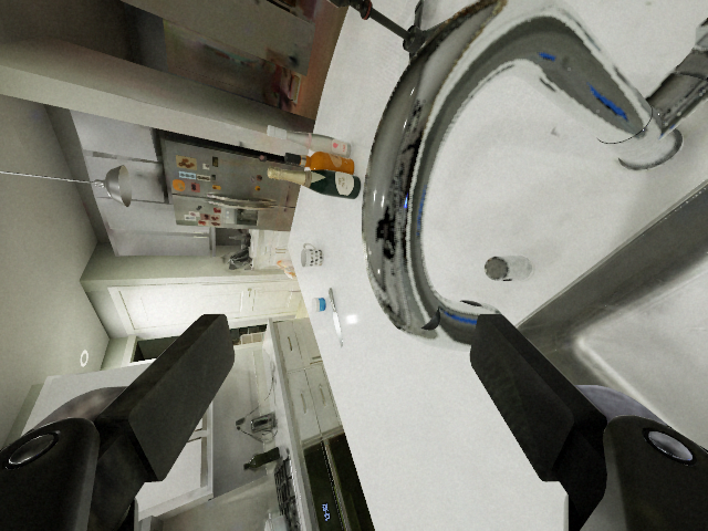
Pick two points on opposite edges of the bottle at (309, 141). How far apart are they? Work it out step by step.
Physical size: about 30.2 cm
Opposite edges: (267, 134), (350, 149)
Size in pixels = sqrt((350 - 267)^2 + (149 - 134)^2) = 84 px
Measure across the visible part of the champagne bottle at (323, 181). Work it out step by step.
Physical size: about 31.6 cm
Opposite edges: (267, 172), (360, 188)
Size in pixels = sqrt((360 - 267)^2 + (188 - 172)^2) = 94 px
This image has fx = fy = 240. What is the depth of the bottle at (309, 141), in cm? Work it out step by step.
Distance from the camera = focal length * physical size / size in pixels = 240 * 30.2 / 84 = 86.3 cm
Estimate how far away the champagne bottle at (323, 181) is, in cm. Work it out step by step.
Distance from the camera = focal length * physical size / size in pixels = 240 * 31.6 / 94 = 80.7 cm
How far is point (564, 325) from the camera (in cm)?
52.4
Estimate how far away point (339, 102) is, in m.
1.008
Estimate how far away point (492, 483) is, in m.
0.460
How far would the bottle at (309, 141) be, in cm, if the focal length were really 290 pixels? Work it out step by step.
Distance from the camera = focal length * physical size / size in pixels = 290 * 30.2 / 84 = 104.3 cm
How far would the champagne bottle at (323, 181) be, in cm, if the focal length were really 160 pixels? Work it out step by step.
Distance from the camera = focal length * physical size / size in pixels = 160 * 31.6 / 94 = 53.8 cm
